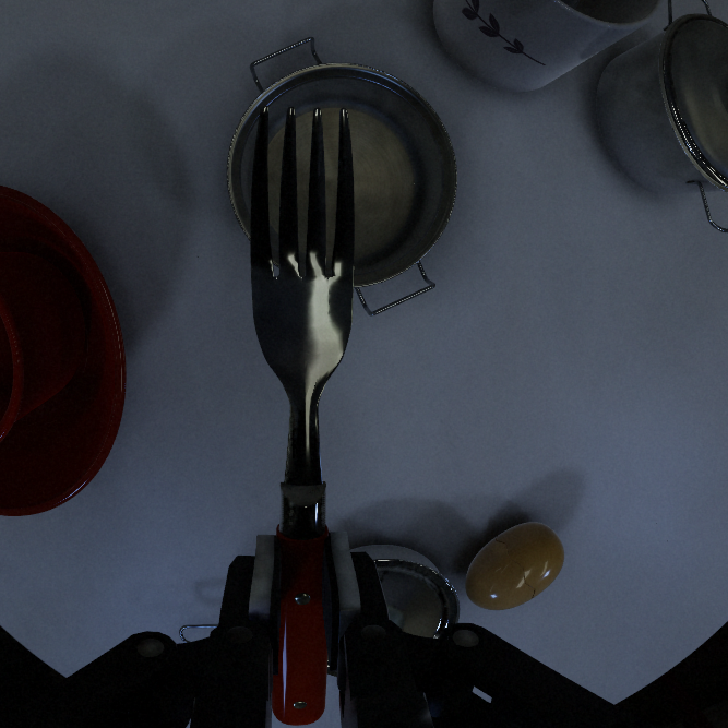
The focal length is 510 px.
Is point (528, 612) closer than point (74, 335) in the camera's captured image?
No

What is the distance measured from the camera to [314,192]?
0.375ft

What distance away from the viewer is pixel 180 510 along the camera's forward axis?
10.64 inches

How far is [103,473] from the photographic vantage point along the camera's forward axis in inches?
10.22

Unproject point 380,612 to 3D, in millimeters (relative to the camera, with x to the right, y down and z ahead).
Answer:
(5, 58, 109)

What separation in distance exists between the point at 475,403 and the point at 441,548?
9.4 cm

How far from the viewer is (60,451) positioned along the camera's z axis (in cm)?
22.7

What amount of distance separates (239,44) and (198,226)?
0.327 ft

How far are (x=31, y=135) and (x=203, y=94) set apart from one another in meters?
0.100

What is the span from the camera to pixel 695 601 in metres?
0.353

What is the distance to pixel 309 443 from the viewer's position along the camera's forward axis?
12.8cm

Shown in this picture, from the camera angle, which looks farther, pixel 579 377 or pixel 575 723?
pixel 579 377

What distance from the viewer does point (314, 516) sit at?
12.9 cm

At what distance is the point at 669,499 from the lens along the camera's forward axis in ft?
1.040

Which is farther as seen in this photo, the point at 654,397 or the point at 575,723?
the point at 654,397

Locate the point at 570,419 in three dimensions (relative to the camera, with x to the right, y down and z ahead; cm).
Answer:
(12.5, 3.4, 28.9)

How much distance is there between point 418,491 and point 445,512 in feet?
0.077
